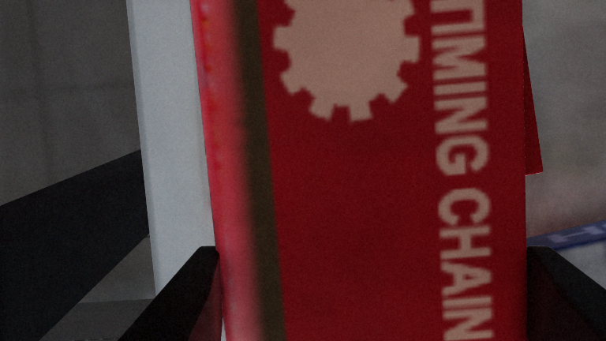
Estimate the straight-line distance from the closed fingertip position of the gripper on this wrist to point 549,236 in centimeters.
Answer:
6.7

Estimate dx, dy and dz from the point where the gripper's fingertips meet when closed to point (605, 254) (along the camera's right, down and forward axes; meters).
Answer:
(0.064, 0.002, 0.031)

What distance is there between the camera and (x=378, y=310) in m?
0.103

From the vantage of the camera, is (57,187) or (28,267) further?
(57,187)

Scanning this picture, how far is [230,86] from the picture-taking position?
3.80 inches

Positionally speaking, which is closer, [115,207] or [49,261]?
[49,261]

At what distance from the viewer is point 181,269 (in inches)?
3.79

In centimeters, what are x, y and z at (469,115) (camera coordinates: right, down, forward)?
(2.9, -1.0, 9.8)

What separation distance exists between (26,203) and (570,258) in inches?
36.44

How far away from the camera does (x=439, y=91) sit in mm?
97

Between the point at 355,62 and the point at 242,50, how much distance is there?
0.019 m

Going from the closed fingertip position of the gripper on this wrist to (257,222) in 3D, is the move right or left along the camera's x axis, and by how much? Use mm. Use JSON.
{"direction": "left", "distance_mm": 19}

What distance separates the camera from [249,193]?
0.100 metres

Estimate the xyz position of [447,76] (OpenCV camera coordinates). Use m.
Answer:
(0.025, -0.016, 0.097)

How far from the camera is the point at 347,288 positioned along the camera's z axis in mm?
103

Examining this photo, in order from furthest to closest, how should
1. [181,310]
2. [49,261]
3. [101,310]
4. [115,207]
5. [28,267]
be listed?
[101,310] > [115,207] > [49,261] > [28,267] > [181,310]

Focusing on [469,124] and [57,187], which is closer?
[469,124]

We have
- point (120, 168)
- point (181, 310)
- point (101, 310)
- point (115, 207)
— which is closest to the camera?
point (181, 310)

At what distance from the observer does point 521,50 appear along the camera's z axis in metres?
0.096

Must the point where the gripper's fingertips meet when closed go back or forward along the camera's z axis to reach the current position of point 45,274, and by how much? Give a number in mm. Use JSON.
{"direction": "forward", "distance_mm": 638}

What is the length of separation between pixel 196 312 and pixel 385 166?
4.0 cm

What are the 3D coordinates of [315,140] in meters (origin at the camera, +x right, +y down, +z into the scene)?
(0.002, -0.005, 0.098)

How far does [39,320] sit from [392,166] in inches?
29.32

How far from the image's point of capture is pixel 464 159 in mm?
99

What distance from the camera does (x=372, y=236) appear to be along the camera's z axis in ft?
0.332

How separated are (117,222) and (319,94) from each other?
100.4 centimetres
